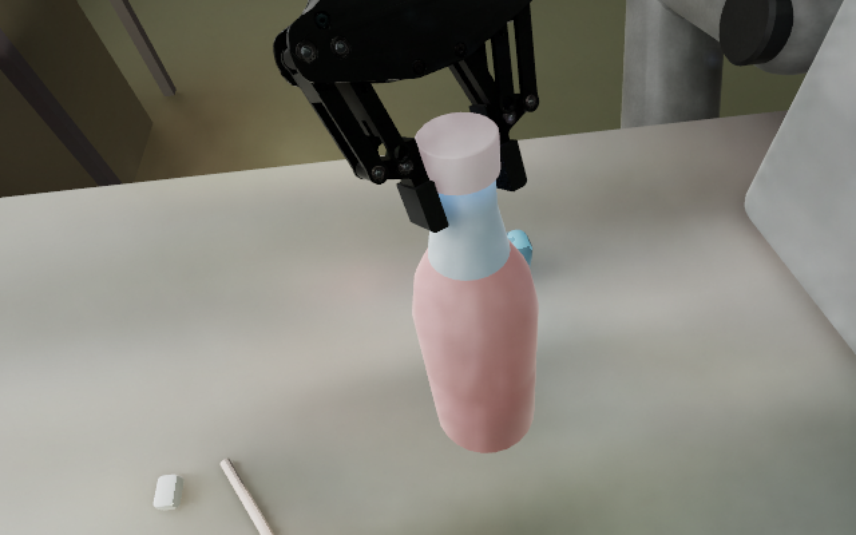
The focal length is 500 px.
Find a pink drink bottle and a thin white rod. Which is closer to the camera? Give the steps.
Pink drink bottle: at (483, 343), depth ~ 21.8 cm
Thin white rod: at (254, 510), depth ~ 38.4 cm
Depths: 21.8 < 38.4
Answer: pink drink bottle
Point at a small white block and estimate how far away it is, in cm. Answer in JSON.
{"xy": [170, 483], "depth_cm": 39.2}
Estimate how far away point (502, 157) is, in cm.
18.5
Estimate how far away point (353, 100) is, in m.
0.162
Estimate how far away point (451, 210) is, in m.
0.185
